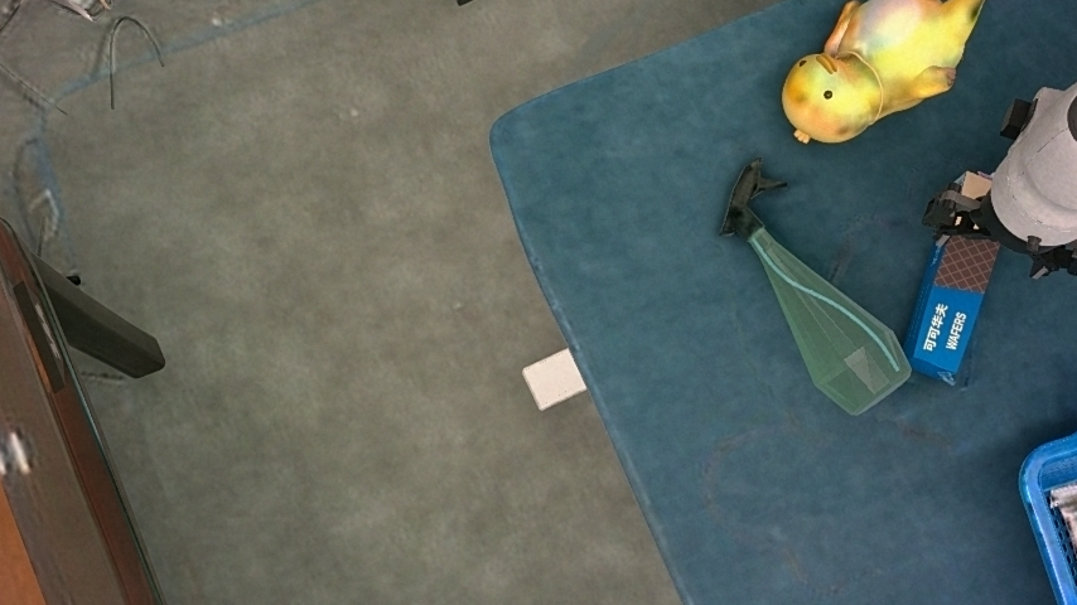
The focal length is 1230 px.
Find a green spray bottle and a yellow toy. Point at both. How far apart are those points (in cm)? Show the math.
Green spray bottle: pixel (877, 357), depth ≈ 115.8 cm
Yellow toy: pixel (863, 82), depth ≈ 122.7 cm
Gap across the image ≈ 27.0 cm
Depth gap = 122.7 - 115.8 = 6.9 cm
Straight-line distance = √(gap across the image² + depth gap²) = √(27.0² + 6.9²) = 27.9 cm
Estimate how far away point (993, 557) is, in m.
1.21
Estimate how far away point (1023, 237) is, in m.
1.01
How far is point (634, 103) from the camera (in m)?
1.28
